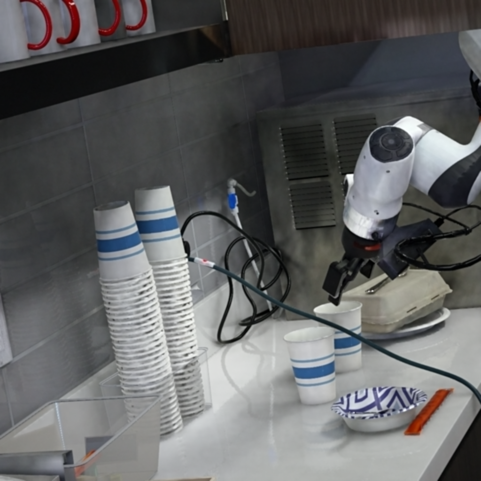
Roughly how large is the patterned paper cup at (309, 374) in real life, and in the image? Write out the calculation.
True size: about 13.5 cm
Edges: (309, 327), (309, 404)
Size in pixels = 404 - 327 = 77 px
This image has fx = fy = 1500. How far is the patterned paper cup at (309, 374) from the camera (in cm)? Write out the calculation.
Distance = focal length * true size / size in pixels = 1500 * 13.5 / 77 = 263.0 cm
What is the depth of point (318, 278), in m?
3.14
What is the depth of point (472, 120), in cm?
296.7
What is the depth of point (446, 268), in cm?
229.4
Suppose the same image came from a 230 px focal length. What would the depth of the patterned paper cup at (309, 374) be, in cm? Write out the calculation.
Distance = focal length * true size / size in pixels = 230 * 13.5 / 77 = 40.3 cm
